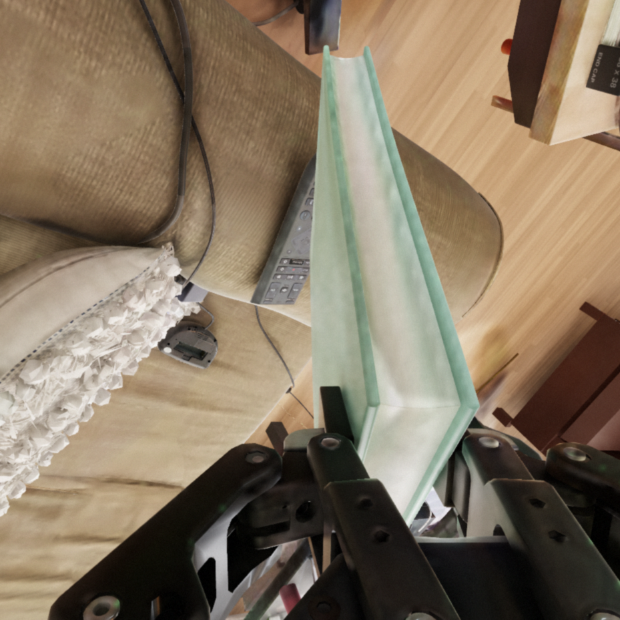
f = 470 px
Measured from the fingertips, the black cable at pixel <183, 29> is 29.4 centimetres away.
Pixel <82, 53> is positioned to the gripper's left.
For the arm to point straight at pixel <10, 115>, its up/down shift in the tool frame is 12.4 centimetres up.
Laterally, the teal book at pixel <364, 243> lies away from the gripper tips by 0.4 centimetres to the left.
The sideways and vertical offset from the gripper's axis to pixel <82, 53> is 15.9 centimetres to the left and 16.3 centimetres up.
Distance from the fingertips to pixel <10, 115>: 29.2 centimetres.
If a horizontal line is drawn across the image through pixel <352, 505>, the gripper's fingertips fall above it.
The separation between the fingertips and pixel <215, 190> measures 27.4 centimetres.
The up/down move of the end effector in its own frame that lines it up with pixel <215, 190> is 7.9 centimetres up.
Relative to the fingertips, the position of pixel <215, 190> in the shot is higher.
